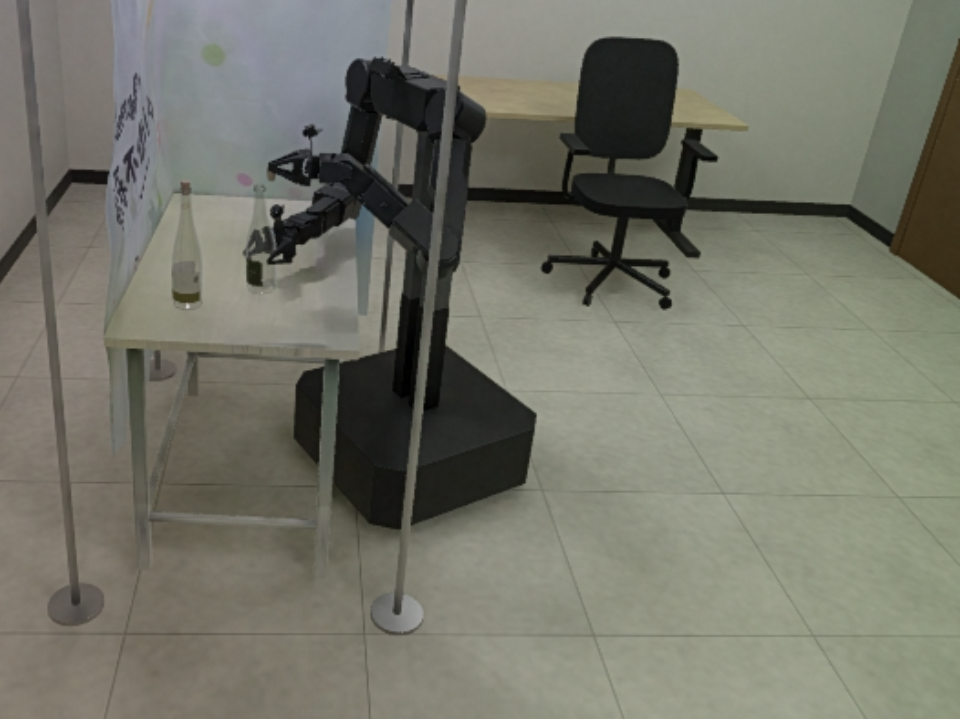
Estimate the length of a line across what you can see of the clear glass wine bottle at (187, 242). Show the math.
Actual size ≈ 30.6 cm
Edge pixels: (187, 189), (187, 309)
Size in pixels = 309 − 189 = 120 px
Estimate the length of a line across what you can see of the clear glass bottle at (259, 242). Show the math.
Actual size ≈ 28.9 cm
Edge pixels: (257, 184), (262, 293)
Size in pixels = √((262 − 257)² + (293 − 184)²) = 109 px
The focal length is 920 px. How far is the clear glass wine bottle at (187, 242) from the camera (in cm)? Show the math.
Distance from the camera = focal length × actual size ÷ size in pixels = 920 × 30.6 ÷ 120 = 234.6 cm
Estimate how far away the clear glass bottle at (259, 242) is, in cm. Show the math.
Distance from the camera = focal length × actual size ÷ size in pixels = 920 × 28.9 ÷ 109 = 243.9 cm
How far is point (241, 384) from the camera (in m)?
3.404
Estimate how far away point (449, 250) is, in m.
2.157
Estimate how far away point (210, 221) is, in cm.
285.4
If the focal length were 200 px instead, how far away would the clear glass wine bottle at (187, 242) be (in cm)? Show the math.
Distance from the camera = focal length × actual size ÷ size in pixels = 200 × 30.6 ÷ 120 = 51.0 cm
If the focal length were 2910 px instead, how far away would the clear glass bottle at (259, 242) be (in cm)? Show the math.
Distance from the camera = focal length × actual size ÷ size in pixels = 2910 × 28.9 ÷ 109 = 771.6 cm
